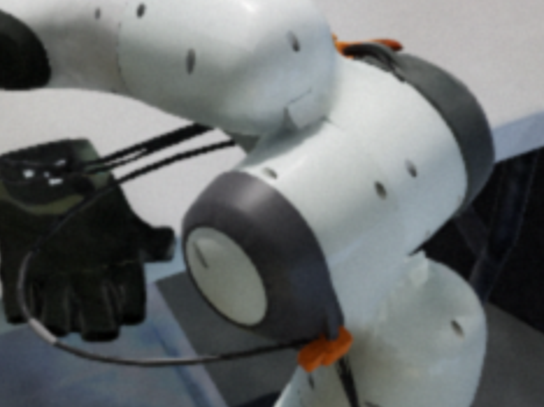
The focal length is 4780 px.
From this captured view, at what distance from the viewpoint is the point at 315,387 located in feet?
9.783

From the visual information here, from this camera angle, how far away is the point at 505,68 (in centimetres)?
373.3

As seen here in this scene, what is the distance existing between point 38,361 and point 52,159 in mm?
299

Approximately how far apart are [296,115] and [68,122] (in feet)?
2.524

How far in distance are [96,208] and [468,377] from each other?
68.5 centimetres

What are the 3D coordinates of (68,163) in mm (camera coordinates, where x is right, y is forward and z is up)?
(-131, 3068, 25)

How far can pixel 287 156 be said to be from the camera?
289.4 cm

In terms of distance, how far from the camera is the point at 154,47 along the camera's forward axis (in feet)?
9.575

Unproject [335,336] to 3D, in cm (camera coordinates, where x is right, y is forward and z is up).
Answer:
(3.9, 290.3, -8.0)

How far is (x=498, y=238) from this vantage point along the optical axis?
4.187 meters

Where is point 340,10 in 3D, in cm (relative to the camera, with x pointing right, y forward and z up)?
(5.4, 375.0, 15.2)

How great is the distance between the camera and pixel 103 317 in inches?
139.09

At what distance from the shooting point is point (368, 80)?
2938mm

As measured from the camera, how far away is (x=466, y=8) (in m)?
3.764

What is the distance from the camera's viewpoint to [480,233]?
424.6 cm
